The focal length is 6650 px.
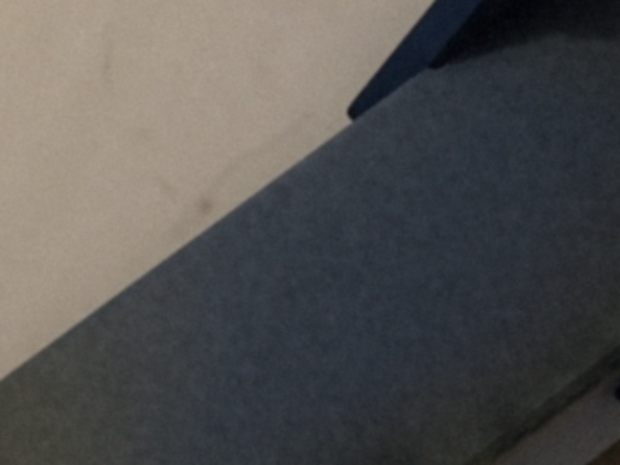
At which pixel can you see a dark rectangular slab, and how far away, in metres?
(488, 196), 0.874 metres

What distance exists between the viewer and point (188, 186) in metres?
0.920

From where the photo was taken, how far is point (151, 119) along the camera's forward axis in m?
0.925

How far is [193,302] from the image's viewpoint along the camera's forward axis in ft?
2.832

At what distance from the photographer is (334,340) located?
862 mm

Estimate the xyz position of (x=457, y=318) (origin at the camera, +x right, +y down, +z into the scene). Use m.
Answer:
(0.019, 0.011, 0.865)

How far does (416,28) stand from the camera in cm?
88.4

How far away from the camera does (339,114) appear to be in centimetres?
92.7

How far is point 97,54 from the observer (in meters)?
0.929

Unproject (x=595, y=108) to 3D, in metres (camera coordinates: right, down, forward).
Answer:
(0.038, -0.016, 0.881)

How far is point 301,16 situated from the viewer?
935 mm
